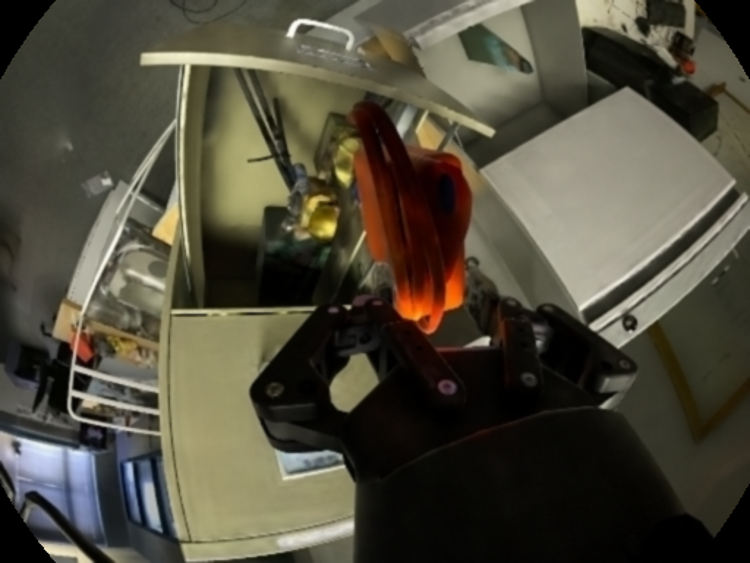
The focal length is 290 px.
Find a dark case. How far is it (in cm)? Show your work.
Position in the image: (299, 264)
Endpoints: (257, 253), (325, 263)
Span in pixels = √((325 − 257)² + (263 − 253)²) = 69 px
True span ≈ 15.8 cm
Distance = focal length × true span / span in pixels = 290 × 15.8 / 69 = 66.4 cm
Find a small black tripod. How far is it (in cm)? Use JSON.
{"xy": [299, 176], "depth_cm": 37.8}
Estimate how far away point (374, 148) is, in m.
0.10
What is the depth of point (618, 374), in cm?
7.5
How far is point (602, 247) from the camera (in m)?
0.29
